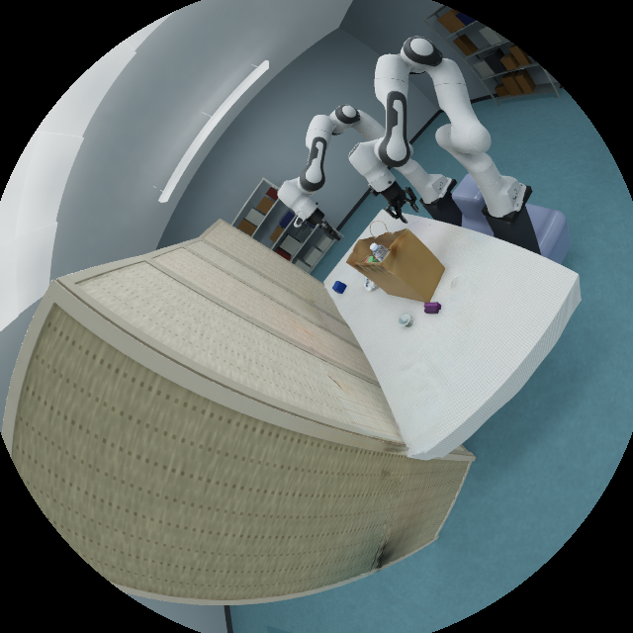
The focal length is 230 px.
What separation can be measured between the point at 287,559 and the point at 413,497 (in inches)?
19.62

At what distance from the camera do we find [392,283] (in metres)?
0.88

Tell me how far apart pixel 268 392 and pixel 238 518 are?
0.957 feet

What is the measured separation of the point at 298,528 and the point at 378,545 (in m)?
0.40

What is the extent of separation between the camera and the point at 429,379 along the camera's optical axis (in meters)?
0.68

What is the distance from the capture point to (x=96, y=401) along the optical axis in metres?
0.24

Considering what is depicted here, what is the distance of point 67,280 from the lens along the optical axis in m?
0.26

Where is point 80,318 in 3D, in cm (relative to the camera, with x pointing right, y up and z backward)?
(-40.4, -0.4, -25.0)

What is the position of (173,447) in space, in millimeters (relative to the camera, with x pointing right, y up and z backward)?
(-247, -227, -304)

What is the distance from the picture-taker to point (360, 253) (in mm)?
976

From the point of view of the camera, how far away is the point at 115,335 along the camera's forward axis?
0.29 m

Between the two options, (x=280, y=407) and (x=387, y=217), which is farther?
(x=387, y=217)

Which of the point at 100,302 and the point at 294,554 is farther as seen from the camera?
the point at 294,554

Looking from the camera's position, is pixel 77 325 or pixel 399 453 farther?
pixel 399 453

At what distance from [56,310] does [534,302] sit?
1116 millimetres

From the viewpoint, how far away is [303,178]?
2.530 ft

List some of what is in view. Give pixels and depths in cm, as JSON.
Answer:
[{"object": "brown paper bag", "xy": [417, 281], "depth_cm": 80.0}]

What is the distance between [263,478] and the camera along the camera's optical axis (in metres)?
0.38
